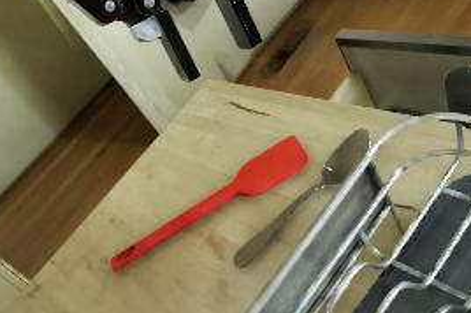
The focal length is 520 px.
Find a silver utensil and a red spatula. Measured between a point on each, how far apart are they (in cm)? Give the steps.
Silver utensil: at (341, 153), depth ≈ 54.3 cm
Red spatula: at (252, 173), depth ≈ 59.3 cm
Difference across the image ≈ 9.0 cm
Depth difference = 59.3 − 54.3 = 5.0 cm
Total distance = √(difference across the image² + depth difference²) = √(9.0² + 5.0²) = 10.3 cm
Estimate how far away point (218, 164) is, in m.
0.648
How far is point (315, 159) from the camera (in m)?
0.570
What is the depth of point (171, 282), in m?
0.555
